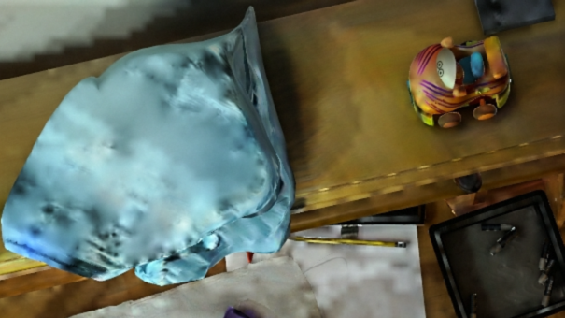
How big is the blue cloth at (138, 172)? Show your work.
Actual size ≈ 36.9 cm
Endpoints: (1, 221), (280, 122)
Size in the image = √((280 - 1)² + (221 - 122)²) = 296 px
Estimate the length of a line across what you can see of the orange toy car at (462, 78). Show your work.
Actual size ≈ 12.9 cm
Endpoints: (409, 91), (510, 68)
Size in the image = √((510 - 409)² + (91 - 68)²) = 104 px
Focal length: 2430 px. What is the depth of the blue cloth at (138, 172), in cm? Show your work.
Distance from the camera = focal length × actual size / size in the image = 2430 × 36.9 / 296 = 302.9 cm
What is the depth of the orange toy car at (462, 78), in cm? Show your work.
Distance from the camera = focal length × actual size / size in the image = 2430 × 12.9 / 104 = 301.4 cm
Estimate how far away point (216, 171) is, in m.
2.966
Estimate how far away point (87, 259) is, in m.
2.983
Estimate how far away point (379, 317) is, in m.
3.443
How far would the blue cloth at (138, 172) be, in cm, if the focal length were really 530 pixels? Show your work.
Distance from the camera = focal length × actual size / size in the image = 530 × 36.9 / 296 = 66.1 cm
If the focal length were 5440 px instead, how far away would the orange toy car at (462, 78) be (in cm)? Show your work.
Distance from the camera = focal length × actual size / size in the image = 5440 × 12.9 / 104 = 674.8 cm
